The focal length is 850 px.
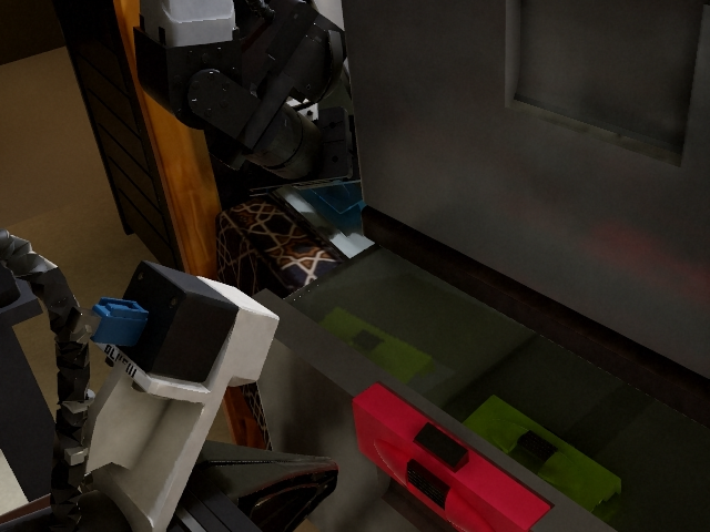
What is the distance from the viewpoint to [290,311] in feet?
1.446

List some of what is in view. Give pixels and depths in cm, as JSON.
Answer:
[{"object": "pinkish-red rectangular block", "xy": [453, 474], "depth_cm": 34.4}]

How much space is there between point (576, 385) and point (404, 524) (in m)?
0.224

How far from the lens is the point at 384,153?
440 millimetres

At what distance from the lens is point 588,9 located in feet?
1.037

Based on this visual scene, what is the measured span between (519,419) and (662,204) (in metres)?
0.257

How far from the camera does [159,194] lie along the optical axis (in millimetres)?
1308

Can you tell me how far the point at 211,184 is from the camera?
0.892 m

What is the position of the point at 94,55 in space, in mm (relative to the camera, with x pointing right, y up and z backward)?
(-398, 322, -1299)

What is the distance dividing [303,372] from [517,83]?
0.561 feet

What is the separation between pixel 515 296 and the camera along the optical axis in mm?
407

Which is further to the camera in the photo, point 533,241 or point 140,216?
point 140,216

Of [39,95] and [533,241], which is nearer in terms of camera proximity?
[533,241]

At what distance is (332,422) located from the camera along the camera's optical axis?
419 millimetres

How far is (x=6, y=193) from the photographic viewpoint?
73.72 inches

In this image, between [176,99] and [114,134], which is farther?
[114,134]

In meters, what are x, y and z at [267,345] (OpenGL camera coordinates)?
(-0.031, -0.028, -0.297)

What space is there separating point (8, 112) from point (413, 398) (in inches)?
84.42
